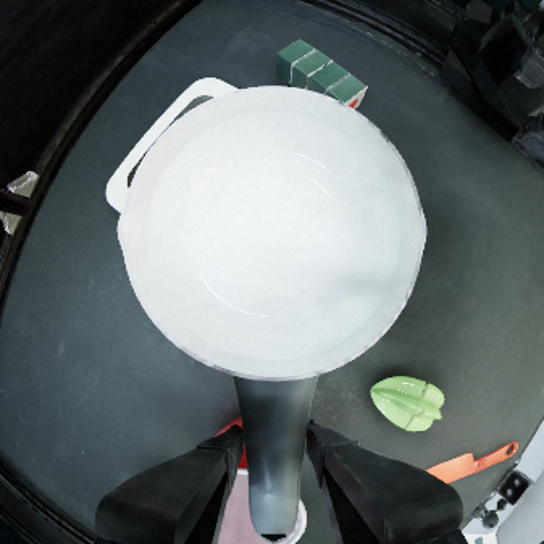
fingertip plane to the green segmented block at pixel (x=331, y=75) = 14.5 cm.
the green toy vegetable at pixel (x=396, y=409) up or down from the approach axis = Down.
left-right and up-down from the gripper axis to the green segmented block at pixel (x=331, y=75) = Right 5.5 cm / up 24.3 cm.
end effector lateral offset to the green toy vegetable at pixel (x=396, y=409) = Right 11.4 cm.
